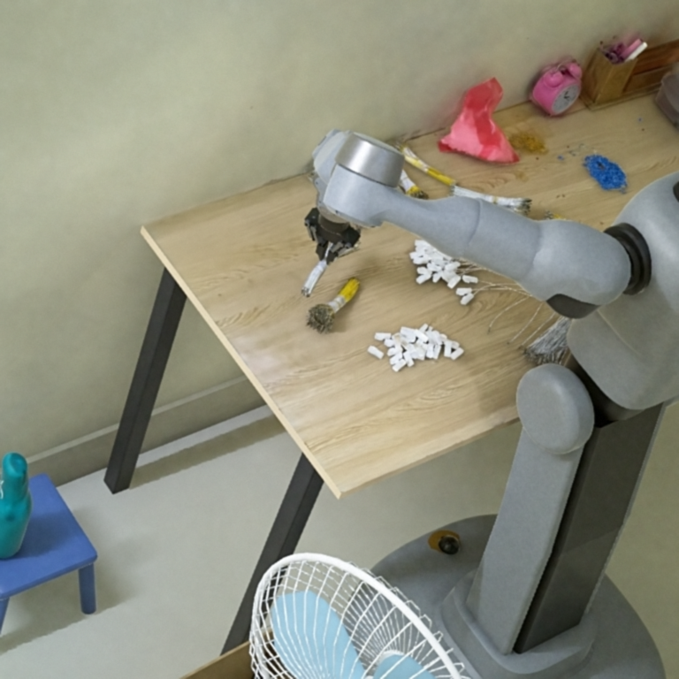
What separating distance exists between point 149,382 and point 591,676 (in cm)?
96.4

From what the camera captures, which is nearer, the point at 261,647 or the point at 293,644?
the point at 293,644

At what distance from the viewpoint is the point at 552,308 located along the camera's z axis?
289.0 cm

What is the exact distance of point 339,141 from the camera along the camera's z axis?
2.941 meters

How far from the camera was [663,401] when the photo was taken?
129.03 inches

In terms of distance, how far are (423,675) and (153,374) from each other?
4.564 ft

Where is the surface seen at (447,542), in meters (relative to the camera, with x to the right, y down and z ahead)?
(0.200, 0.375, 3.775)

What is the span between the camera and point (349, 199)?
2.748 m

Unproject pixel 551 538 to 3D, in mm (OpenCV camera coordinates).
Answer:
(348, 328, 3356)

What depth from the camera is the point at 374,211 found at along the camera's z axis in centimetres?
275.4

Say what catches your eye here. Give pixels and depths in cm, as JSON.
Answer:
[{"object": "pink alarm clock", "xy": [553, 87], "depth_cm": 381.9}, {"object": "standing fan", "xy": [320, 644], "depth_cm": 260.4}, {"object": "red plastic bag", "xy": [478, 101], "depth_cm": 371.9}]

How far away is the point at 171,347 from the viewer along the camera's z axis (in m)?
3.679

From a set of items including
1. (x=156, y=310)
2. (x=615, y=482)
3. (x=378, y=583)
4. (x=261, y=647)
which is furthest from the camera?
(x=156, y=310)

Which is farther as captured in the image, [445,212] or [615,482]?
[615,482]

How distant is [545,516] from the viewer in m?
3.336

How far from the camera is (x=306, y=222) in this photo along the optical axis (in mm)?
3300

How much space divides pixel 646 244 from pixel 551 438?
44.2cm

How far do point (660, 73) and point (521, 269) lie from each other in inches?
51.63
